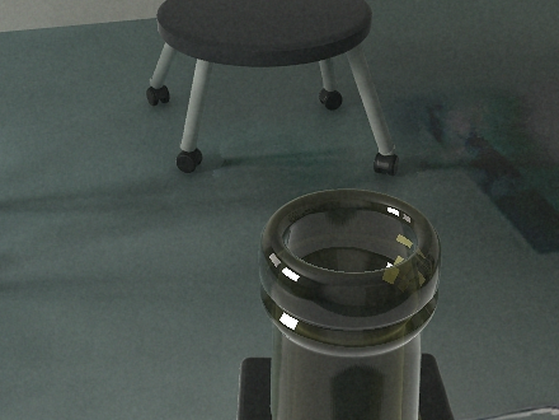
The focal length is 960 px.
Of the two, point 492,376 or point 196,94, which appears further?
point 196,94

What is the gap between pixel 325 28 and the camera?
77.90 inches

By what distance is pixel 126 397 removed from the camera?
1723 mm

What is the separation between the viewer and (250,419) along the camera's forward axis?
0.562 feet

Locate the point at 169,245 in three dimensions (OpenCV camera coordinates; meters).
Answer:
(-0.243, 0.077, 2.139)

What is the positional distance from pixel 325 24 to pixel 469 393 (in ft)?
2.615

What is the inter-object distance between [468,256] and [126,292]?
735 mm

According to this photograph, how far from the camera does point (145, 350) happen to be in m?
1.833

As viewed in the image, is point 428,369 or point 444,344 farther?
point 444,344

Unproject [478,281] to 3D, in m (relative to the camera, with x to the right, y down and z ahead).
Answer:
(0.414, 0.149, 2.017)

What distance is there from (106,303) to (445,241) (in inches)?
29.66

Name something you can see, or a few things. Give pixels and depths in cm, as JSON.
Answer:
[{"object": "stool", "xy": [281, 3], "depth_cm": 210.8}, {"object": "wine bottle", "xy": [344, 405], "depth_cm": 15.8}]

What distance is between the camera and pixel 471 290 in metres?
1.990

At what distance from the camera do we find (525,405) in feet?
5.590

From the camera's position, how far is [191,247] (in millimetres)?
2130

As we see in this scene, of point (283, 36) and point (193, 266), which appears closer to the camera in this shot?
point (283, 36)

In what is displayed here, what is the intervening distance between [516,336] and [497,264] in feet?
0.798

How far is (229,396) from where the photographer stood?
1.725 metres
